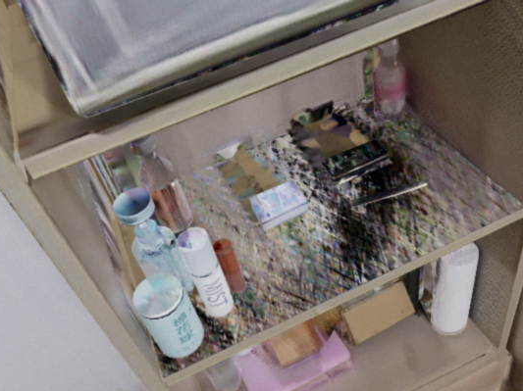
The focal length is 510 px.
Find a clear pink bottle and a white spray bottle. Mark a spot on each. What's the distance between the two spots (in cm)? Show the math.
Clear pink bottle: pixel (394, 90), depth ≈ 71.6 cm
White spray bottle: pixel (201, 249), depth ≈ 48.7 cm
Difference across the image ≈ 31.5 cm
Depth difference = 71.6 - 48.7 = 22.9 cm
Distance = √(difference across the image² + depth difference²) = √(31.5² + 22.9²) = 38.9 cm
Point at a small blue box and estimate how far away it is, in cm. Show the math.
Pixel: (289, 199)
Opposite edges: (256, 214), (302, 195)
Apparent size = √((302 - 256)² + (214 - 195)²) = 50 px
True size ≈ 6.3 cm
Distance = focal length × true size / apparent size = 510 × 6.3 / 50 = 64.3 cm
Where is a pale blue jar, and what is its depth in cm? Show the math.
Pixel: (163, 309)
Opposite edges: (146, 327), (192, 304)
Apparent size = √((192 - 146)² + (327 - 304)²) = 51 px
True size ≈ 4.9 cm
Distance = focal length × true size / apparent size = 510 × 4.9 / 51 = 49.0 cm
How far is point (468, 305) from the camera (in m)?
0.78
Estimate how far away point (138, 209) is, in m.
0.50
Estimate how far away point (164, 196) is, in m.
0.62
